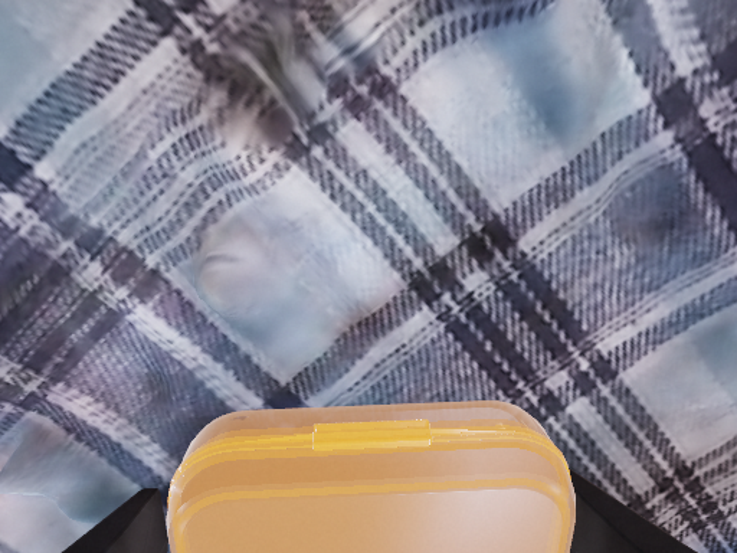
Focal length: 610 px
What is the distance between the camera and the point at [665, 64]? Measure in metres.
Somewhere near 0.085 metres.

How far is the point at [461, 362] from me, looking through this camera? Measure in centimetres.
Somewhere near 10.3 centimetres.

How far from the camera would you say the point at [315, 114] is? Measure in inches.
The camera is 3.2 inches from the point at [315, 114].

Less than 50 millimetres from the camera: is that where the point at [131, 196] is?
No

